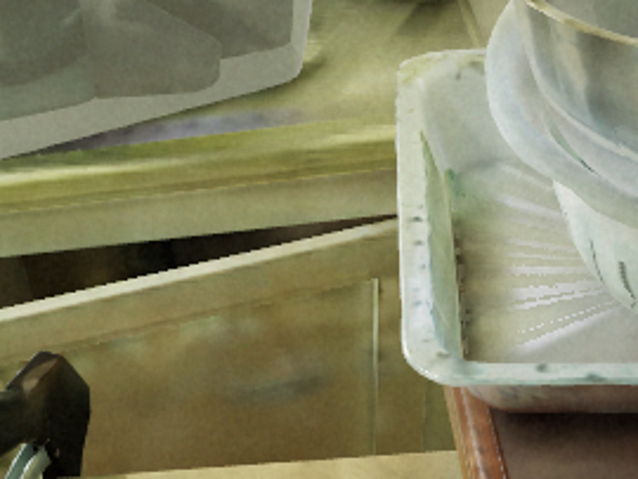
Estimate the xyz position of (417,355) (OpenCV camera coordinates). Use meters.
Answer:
(0.044, 0.053, 0.518)

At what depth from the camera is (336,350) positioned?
1.199 meters

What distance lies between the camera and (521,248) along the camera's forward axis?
0.652m

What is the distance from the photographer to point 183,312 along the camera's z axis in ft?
3.569

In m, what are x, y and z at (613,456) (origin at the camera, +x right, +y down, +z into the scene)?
(0.136, 0.102, 0.541)

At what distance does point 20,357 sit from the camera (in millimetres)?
1060

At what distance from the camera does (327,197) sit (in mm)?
1096

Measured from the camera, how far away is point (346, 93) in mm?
1091

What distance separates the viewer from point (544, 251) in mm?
650

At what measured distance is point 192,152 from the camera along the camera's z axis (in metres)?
1.011

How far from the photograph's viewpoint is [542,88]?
20.00 inches
